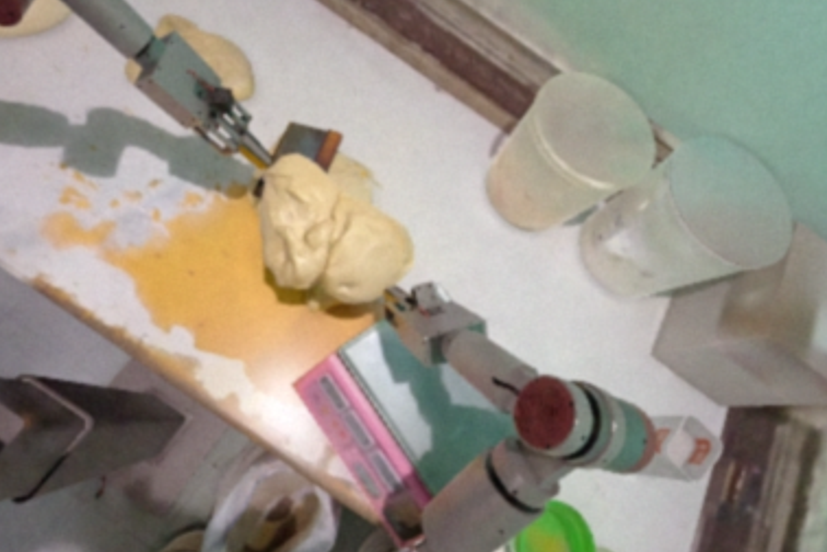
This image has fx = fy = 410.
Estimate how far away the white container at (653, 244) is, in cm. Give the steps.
Real span ~ 24.6 cm
Edge pixels: (667, 158), (697, 282)
Span in the image = sqrt((697 - 667)**2 + (282 - 158)**2) = 128 px
Distance = focal length * real span / span in the image = 410 * 24.6 / 128 = 78.8 cm
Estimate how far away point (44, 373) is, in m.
1.41
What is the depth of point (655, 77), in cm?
78.2
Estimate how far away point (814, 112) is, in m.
0.69
